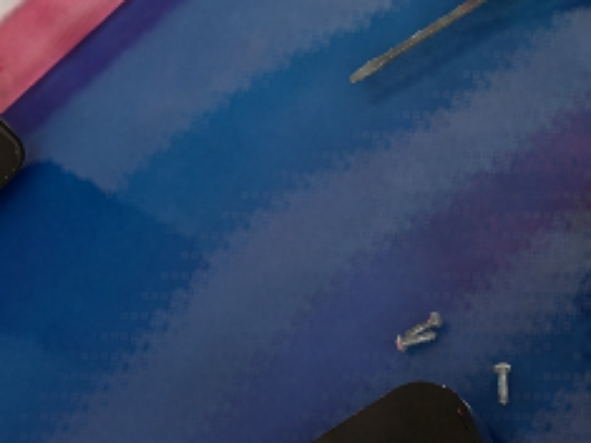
Input: Estimate depth: pixel [199, 318]. [inches]
Output: 15.3 inches
Input: Estimate depth: pixel [401, 376]. [inches]
Output: 13.3 inches
Input: Estimate depth: pixel [290, 361]. [inches]
Output: 14.2 inches
